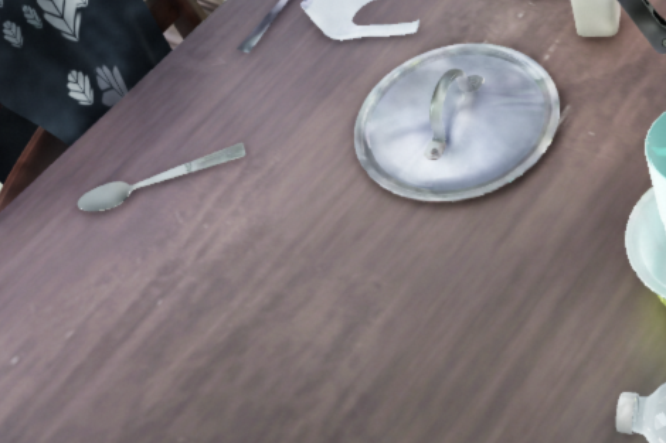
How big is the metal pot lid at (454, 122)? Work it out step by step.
Physical span ≈ 19.4 cm
Edge pixels: (357, 155), (556, 89)
Span in pixels = √((556 − 357)² + (155 − 89)²) = 210 px
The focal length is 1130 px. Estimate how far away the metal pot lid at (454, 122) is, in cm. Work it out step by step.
Distance = focal length × physical span / span in pixels = 1130 × 19.4 / 210 = 104.4 cm
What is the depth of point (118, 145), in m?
1.118
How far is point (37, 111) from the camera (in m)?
1.128
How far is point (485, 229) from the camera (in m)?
0.971
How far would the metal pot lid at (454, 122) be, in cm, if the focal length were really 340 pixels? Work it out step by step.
Distance = focal length × physical span / span in pixels = 340 × 19.4 / 210 = 31.4 cm
